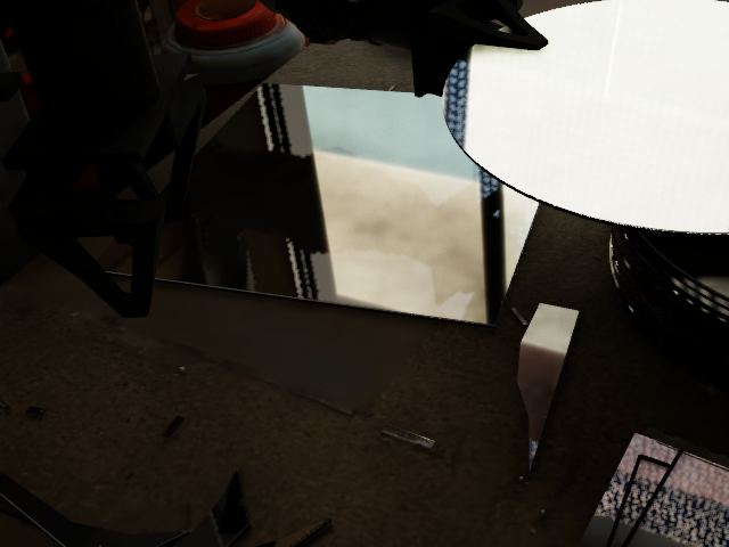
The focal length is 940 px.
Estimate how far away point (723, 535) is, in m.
0.43
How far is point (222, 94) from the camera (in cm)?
166.3
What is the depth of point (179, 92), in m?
0.49
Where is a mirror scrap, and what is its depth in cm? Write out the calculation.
Position in the image: (548, 331)
Opposite edges: (517, 383), (555, 395)
Span in pixels = √((555 - 517)² + (395 - 383)²) = 40 px
True span ≈ 2.4 cm
Distance from the camera = focal length · true span / span in pixels = 940 · 2.4 / 40 = 56.4 cm
